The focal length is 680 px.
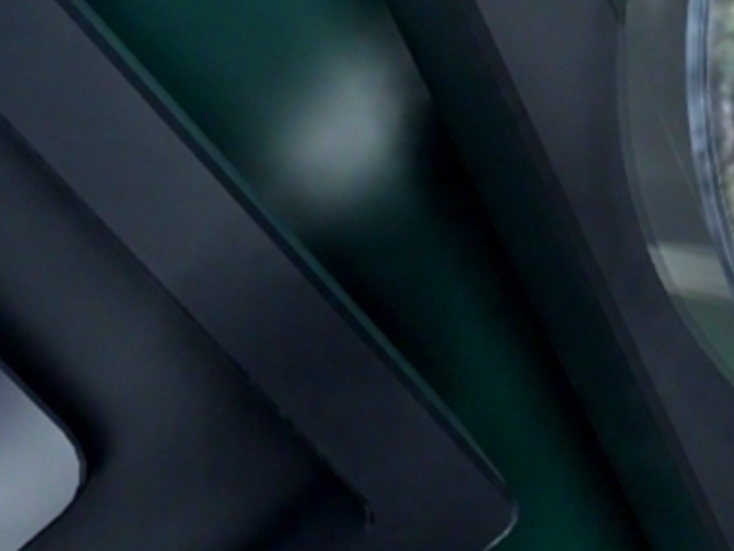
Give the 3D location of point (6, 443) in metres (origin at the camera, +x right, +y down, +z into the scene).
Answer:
(-0.049, 0.023, 0.088)

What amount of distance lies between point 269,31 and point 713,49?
0.193ft

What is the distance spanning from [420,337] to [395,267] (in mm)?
12

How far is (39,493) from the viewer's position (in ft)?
0.29

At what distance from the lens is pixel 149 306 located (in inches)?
3.69

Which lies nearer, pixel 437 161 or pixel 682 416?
pixel 682 416

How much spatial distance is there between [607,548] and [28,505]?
0.314 feet

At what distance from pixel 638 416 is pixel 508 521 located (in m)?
0.02

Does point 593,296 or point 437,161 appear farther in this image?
point 437,161

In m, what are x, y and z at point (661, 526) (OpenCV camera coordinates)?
(0.045, 0.038, 0.108)

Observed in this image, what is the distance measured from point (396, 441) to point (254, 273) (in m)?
0.03

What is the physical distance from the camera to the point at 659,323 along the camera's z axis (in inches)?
3.26

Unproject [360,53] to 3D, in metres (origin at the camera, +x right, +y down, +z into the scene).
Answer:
(-0.001, -0.034, 0.106)

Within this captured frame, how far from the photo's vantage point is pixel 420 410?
0.267ft

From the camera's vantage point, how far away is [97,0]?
10.0cm

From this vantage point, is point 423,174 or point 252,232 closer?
point 252,232

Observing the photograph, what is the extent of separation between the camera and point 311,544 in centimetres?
8.9

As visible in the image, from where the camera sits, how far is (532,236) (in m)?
0.10

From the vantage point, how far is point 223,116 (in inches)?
4.11

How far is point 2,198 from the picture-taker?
0.293 ft

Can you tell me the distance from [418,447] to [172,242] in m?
0.04
